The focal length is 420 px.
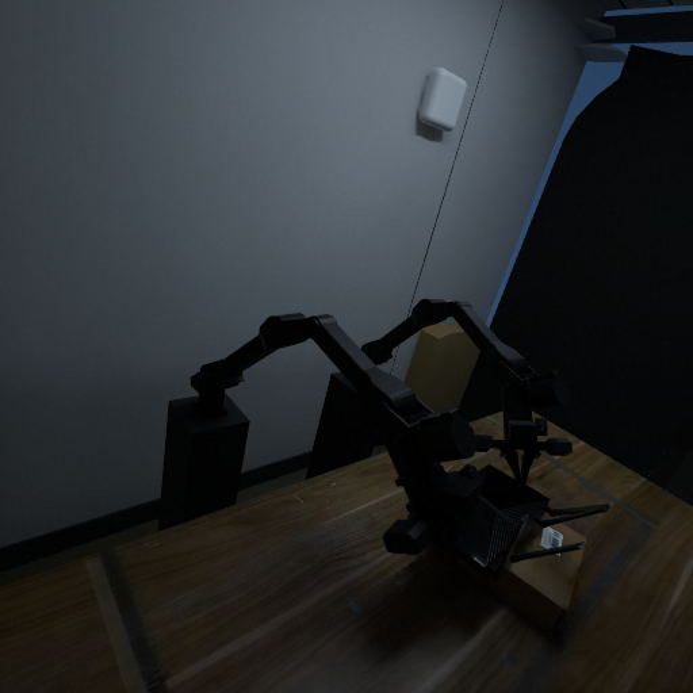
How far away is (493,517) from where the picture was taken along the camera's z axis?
71.9 cm

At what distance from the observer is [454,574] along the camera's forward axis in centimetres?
73.6

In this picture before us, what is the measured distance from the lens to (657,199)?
203.8 cm

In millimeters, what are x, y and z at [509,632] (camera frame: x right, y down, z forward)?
(253, 444, 659)

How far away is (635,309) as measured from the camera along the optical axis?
2143mm

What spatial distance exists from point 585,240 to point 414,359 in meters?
1.113

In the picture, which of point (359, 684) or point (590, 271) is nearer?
point (359, 684)

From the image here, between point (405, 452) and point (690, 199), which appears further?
point (690, 199)

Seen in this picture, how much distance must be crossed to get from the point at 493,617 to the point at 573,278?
211.9cm

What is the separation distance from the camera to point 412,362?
2.396 meters

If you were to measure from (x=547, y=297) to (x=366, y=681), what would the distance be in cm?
233.9

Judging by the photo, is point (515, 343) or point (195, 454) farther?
point (515, 343)

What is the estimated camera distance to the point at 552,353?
2466mm

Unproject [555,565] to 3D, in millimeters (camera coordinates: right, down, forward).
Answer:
(359, 375, 729)

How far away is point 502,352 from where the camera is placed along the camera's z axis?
2.976 feet

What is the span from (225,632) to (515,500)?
52.4 cm

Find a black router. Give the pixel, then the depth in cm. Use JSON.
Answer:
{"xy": [494, 525], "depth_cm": 70.2}

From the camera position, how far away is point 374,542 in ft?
2.494
